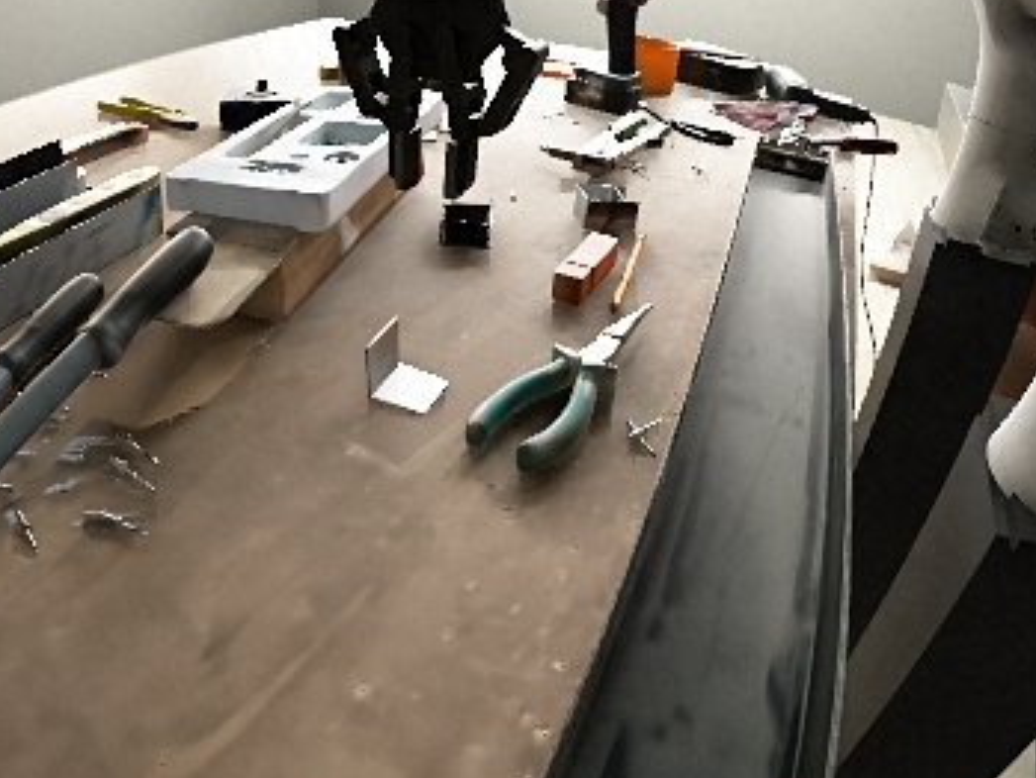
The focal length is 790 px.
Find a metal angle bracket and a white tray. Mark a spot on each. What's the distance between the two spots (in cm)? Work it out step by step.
Metal angle bracket: pixel (402, 393), depth ≈ 49.7 cm
White tray: pixel (316, 212), depth ≈ 56.4 cm
Offset in the image plane ≈ 14.1 cm
Depth offset = 56.4 − 49.7 = 6.7 cm
Straight-line distance = √(offset in the image plane² + depth offset²) = √(14.1² + 6.7²) = 15.6 cm
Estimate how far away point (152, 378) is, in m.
0.493
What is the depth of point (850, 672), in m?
0.626
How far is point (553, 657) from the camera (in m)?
0.327
